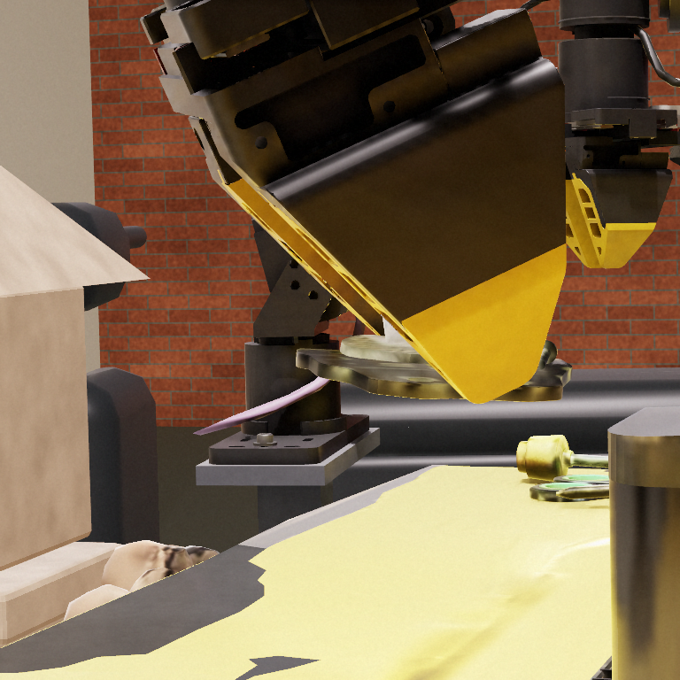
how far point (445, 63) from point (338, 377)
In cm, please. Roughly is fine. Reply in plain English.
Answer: Between point (445, 63) and point (338, 377), the distance is 8 centimetres.
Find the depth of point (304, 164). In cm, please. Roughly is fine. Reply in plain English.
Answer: Point (304, 164) lies at roughly 38 centimetres from the camera.
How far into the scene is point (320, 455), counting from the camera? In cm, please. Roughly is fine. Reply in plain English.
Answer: From where the picture was taken, point (320, 455) is about 123 centimetres away.
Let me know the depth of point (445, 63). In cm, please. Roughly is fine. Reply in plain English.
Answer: Along the camera's viewing axis, point (445, 63) is 38 centimetres out.
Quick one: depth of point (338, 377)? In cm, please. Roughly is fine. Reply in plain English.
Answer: The depth at point (338, 377) is 43 centimetres.
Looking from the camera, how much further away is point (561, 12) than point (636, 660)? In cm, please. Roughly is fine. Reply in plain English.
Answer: The difference in camera distance, point (561, 12) minus point (636, 660), is 75 centimetres.
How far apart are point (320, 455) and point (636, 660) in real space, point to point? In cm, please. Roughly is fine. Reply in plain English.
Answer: The vector from point (320, 455) to point (636, 660) has a length of 71 centimetres.
